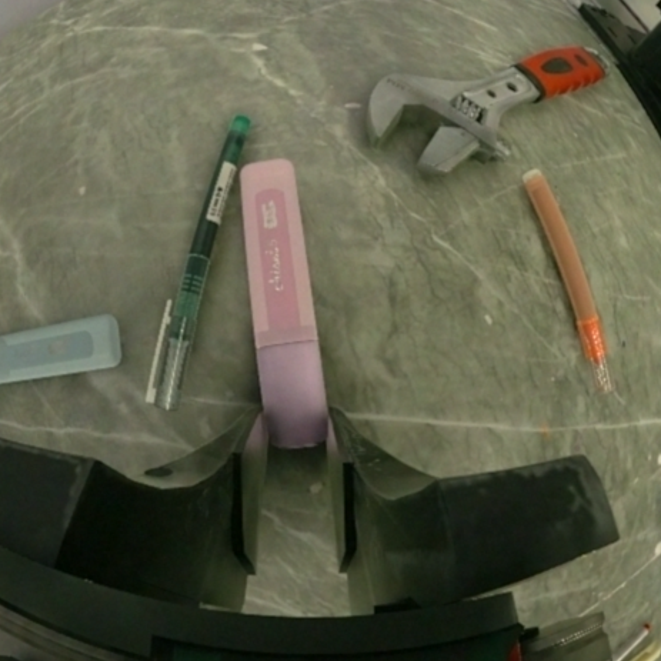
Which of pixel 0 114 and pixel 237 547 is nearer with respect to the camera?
pixel 237 547

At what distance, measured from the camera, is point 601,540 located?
0.03 metres

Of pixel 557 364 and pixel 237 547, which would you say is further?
pixel 557 364

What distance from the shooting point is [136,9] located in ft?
0.55

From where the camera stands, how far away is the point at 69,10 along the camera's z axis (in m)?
0.17

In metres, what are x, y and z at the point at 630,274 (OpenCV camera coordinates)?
(0.187, -0.032, 0.169)

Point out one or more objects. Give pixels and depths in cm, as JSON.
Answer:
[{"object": "purple highlighter cap", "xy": [289, 397], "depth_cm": 13.1}, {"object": "orange marker pen", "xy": [568, 257], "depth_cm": 15.3}, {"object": "pink highlighter pen", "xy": [284, 284], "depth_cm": 13.5}, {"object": "adjustable wrench", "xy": [430, 94], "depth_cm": 15.1}, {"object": "dark green pen", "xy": [189, 309], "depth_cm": 14.0}, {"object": "blue highlighter pen", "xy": [90, 334], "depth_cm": 13.2}]

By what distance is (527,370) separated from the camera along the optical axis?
0.16 metres

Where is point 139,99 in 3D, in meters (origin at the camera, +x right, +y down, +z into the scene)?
(-0.111, -0.136, 0.160)

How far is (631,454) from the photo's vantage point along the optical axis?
158 mm

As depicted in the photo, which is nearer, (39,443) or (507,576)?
(507,576)

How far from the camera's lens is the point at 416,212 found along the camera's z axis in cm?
16.2

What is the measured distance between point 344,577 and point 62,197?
0.24m

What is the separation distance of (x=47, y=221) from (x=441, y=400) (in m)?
0.22

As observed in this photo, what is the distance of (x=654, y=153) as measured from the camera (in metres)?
0.18

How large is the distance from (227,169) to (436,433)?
0.496ft

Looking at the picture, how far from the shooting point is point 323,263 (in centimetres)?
15.6

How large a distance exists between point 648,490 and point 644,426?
0.158ft
